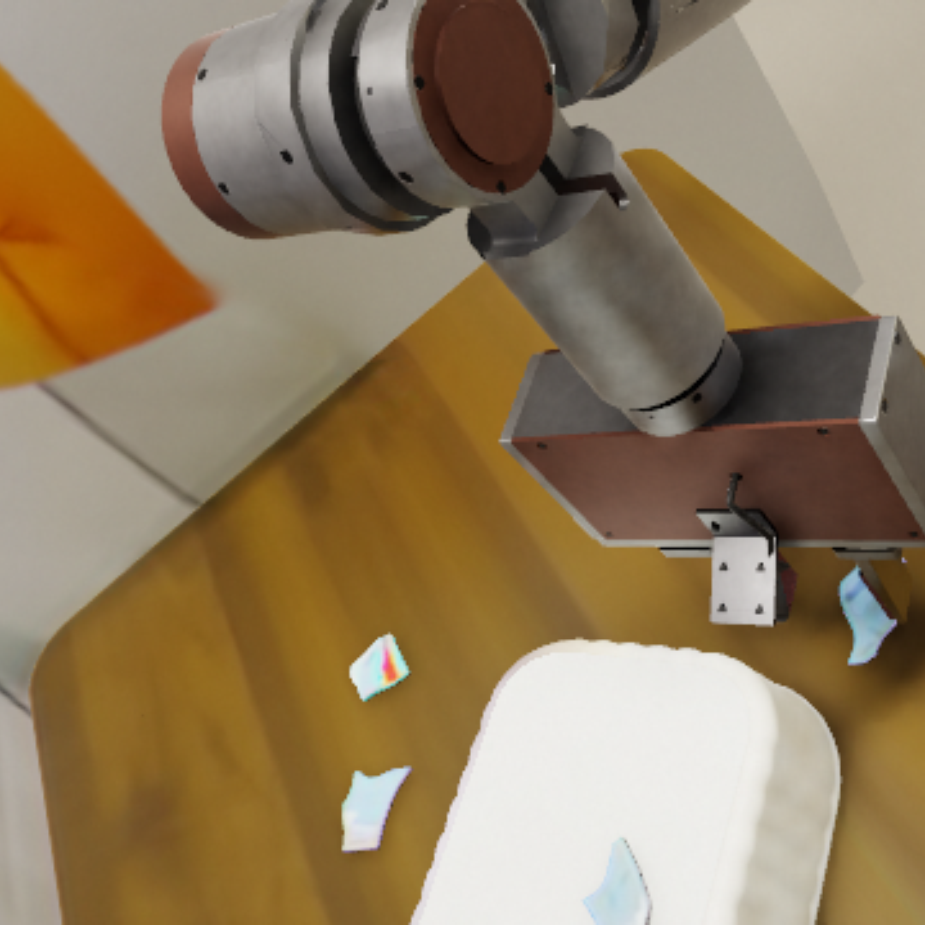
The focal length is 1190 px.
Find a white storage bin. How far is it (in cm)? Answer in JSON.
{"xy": [710, 810], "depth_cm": 47.6}
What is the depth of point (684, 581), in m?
0.626
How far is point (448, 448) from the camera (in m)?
0.778
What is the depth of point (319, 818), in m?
0.662
